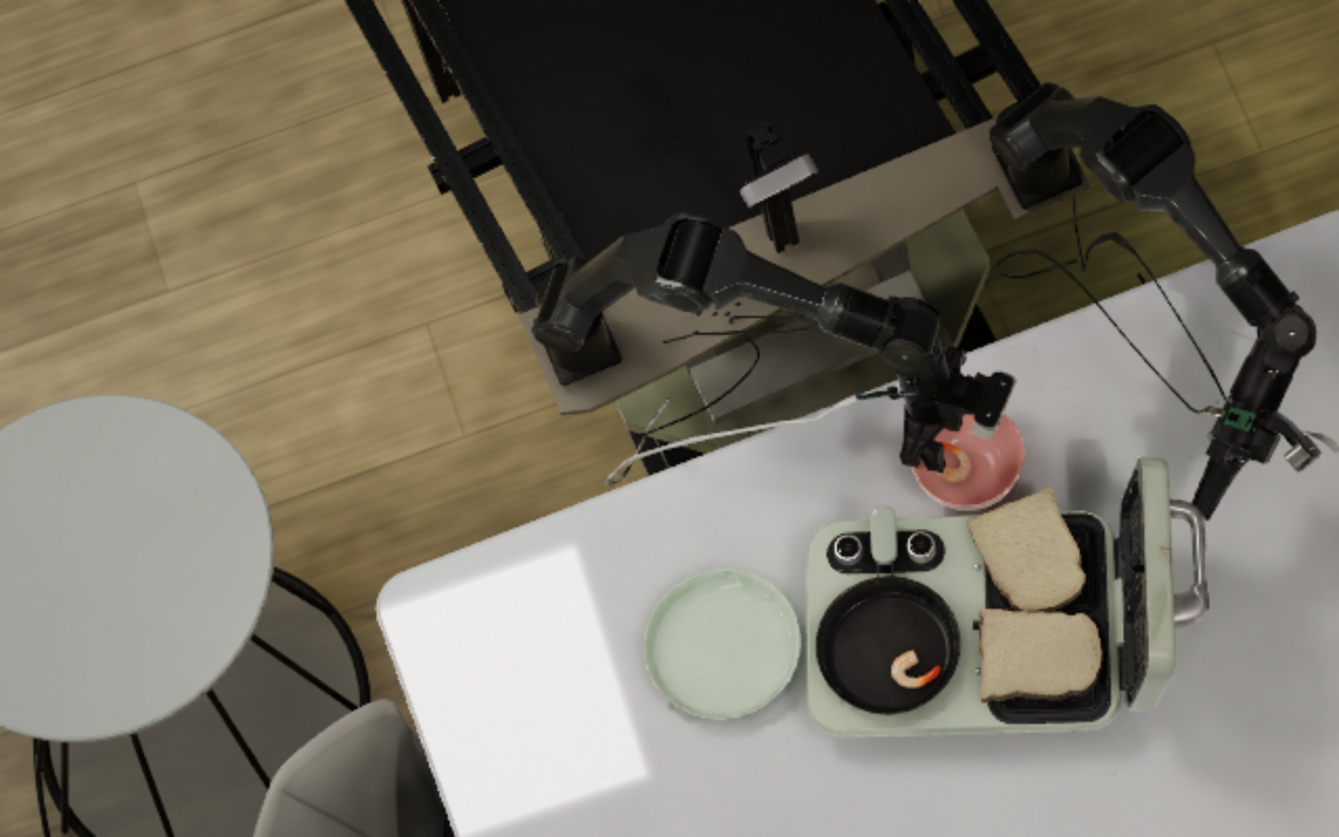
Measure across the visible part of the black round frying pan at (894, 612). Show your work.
Actual size ≈ 14.9 cm
Edges: (841, 592), (959, 648)
Apparent size = sqrt((959 - 841)^2 + (648 - 592)^2) = 131 px
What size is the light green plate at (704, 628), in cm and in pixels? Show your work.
Actual size ≈ 18.0 cm
Edges: (652, 679), (792, 609)
Apparent size = sqrt((792 - 652)^2 + (679 - 609)^2) = 157 px
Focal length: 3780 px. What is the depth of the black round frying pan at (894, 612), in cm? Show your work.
Distance from the camera = focal length * actual size / apparent size = 3780 * 14.9 / 131 = 429.9 cm
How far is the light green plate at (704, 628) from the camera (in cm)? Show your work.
Distance from the camera = focal length * actual size / apparent size = 3780 * 18.0 / 157 = 433.4 cm
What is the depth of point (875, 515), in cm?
429.3
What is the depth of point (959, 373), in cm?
425.6
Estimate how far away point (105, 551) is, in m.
4.706
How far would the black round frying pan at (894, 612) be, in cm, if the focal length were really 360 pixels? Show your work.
Distance from the camera = focal length * actual size / apparent size = 360 * 14.9 / 131 = 40.9 cm
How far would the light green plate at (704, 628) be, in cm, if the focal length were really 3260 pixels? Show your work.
Distance from the camera = focal length * actual size / apparent size = 3260 * 18.0 / 157 = 373.8 cm
